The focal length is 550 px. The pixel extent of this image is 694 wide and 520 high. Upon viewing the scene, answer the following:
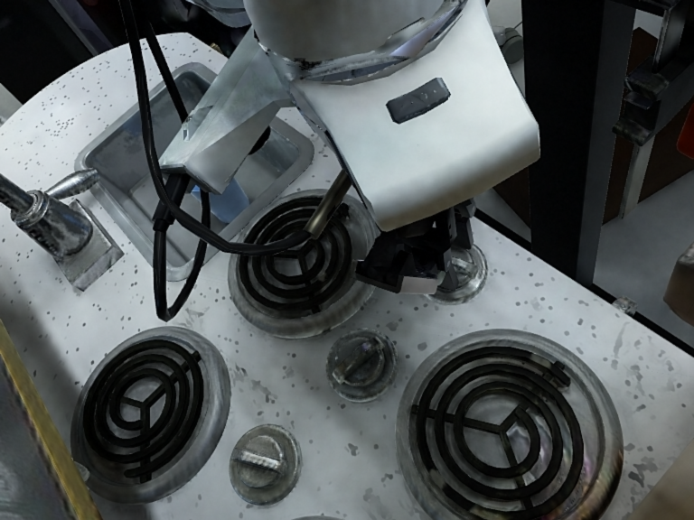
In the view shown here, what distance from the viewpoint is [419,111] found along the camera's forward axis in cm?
18.6

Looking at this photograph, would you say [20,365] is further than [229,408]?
No

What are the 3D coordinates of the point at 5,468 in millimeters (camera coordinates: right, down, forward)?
(-79, 48, 127)

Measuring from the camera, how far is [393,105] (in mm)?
188

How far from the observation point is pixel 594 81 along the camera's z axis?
1.587 feet

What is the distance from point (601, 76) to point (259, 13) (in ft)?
1.301

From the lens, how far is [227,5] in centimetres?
96.9

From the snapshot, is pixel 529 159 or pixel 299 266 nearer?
pixel 529 159

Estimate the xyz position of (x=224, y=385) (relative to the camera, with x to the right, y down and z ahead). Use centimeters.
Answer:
(-9.2, 9.4, 41.1)

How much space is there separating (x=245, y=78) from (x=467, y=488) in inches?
10.37

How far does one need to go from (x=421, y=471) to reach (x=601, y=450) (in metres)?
0.105

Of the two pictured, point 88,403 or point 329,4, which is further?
point 88,403

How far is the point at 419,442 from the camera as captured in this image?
33.9 cm

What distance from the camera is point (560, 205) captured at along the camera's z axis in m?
0.678

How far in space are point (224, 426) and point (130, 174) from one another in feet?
1.231

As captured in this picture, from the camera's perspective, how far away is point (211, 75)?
61.0 cm

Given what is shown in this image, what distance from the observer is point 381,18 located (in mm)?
177
